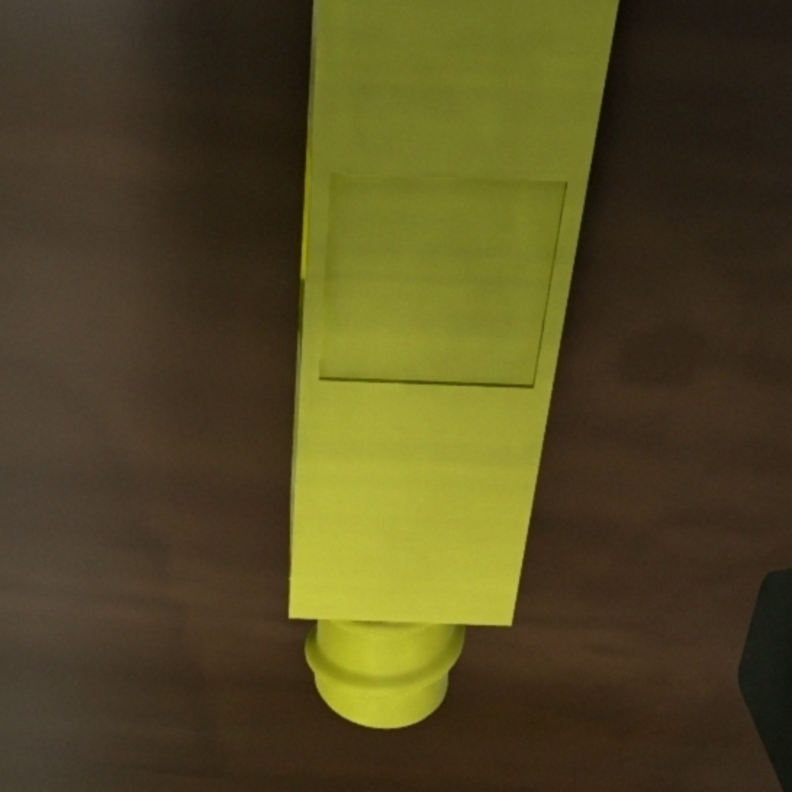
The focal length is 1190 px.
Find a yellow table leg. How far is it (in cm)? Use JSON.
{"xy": [401, 80], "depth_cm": 12.2}
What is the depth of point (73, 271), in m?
0.166
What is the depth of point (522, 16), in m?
0.118
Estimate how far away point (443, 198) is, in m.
0.129
